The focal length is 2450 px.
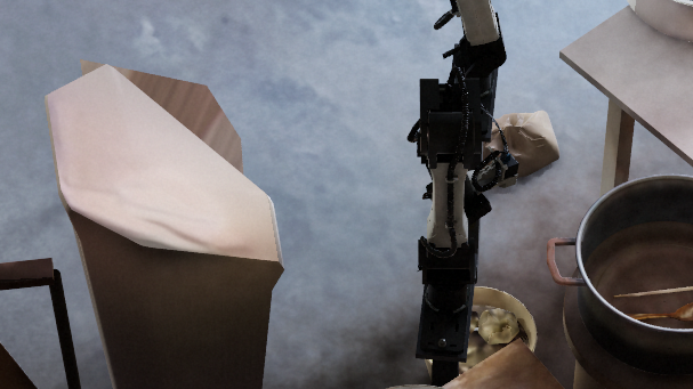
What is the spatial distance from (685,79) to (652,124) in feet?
0.400

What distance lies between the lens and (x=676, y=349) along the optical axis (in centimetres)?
380.9

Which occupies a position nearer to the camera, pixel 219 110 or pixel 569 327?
pixel 569 327

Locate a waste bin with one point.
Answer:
(525, 318)

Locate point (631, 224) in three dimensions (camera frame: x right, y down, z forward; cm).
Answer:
(46.9, 4.9, 402.9)

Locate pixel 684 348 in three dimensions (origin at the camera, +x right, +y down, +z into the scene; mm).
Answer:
(525, 239, 3807)

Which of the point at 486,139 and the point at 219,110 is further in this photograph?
the point at 219,110

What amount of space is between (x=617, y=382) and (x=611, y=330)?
0.339 feet

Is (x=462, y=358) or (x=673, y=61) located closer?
(x=462, y=358)

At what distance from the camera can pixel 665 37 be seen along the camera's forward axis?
428.4 centimetres

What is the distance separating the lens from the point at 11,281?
154.89 inches

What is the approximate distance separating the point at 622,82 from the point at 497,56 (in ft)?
0.858

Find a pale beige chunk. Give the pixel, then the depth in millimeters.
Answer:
[501, 325], 4375 millimeters

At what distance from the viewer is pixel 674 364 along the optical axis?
3.841 meters

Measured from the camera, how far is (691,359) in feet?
12.575

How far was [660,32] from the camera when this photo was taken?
4291 millimetres

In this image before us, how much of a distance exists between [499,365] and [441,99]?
449 mm

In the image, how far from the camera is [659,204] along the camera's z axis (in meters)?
4.006

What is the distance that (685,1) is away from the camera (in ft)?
13.728
